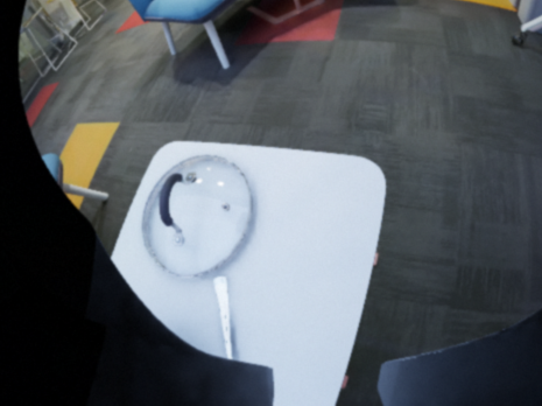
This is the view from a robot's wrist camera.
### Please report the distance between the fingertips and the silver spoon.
25.6 cm

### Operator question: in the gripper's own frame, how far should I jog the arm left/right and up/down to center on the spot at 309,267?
right: 0.3 cm, down: 4.4 cm

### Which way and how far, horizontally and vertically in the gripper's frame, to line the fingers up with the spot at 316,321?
right: 0.9 cm, down: 9.4 cm

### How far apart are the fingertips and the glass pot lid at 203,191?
29.4 cm

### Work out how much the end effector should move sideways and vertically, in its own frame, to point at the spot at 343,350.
right: 3.6 cm, down: 11.8 cm

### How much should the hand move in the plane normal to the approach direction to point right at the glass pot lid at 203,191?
left: 12.6 cm, up: 3.3 cm

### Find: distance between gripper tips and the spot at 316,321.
21.0 cm

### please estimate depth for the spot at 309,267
29.7 cm

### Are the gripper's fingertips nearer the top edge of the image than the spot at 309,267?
no

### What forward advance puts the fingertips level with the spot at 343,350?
16.7 cm

